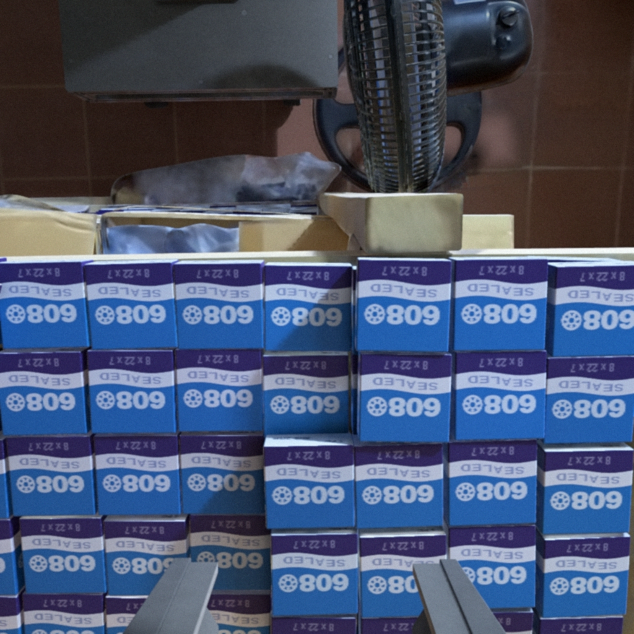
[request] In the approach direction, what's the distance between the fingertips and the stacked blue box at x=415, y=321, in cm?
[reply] 6.9 centimeters
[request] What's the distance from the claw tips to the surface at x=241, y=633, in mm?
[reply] 126 millimeters
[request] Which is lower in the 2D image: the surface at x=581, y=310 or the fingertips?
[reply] the fingertips
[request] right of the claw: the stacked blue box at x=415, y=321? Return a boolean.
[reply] true
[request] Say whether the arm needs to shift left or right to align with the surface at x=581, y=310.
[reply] right
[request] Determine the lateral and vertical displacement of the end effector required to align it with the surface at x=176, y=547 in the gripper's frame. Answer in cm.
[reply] left: 6.0 centimeters / down: 2.9 centimeters
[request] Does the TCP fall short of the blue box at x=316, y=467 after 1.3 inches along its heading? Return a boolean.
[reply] true
